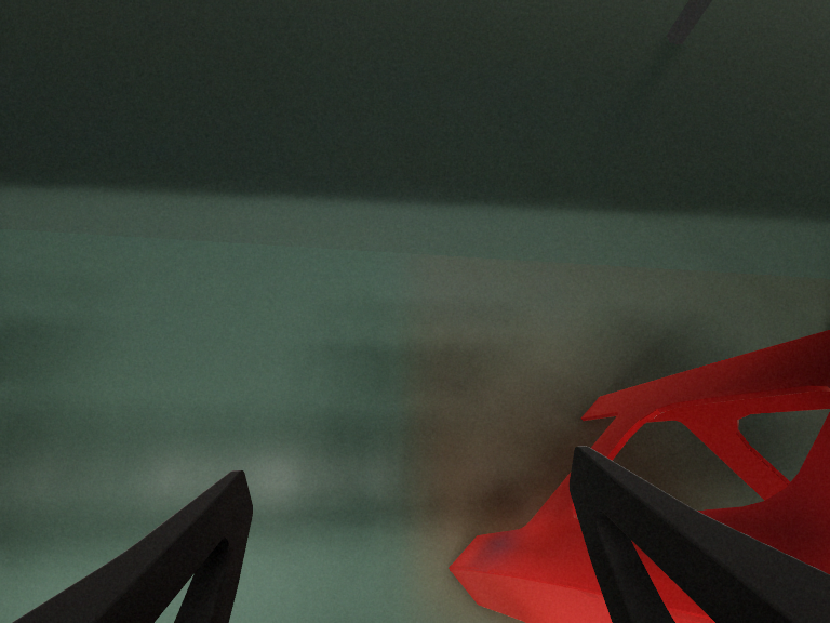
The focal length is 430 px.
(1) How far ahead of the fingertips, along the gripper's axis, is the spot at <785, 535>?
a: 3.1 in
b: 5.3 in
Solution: a
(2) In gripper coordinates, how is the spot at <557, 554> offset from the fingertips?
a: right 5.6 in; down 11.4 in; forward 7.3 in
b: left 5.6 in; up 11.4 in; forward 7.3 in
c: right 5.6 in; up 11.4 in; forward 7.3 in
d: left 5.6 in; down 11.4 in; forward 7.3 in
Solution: a
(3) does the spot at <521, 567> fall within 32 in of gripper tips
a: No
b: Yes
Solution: b
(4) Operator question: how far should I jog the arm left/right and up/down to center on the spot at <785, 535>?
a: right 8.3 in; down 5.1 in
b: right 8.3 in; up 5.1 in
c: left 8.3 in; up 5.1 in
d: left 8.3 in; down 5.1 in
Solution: a
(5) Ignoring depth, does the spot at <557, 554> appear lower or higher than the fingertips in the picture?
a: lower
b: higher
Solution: a
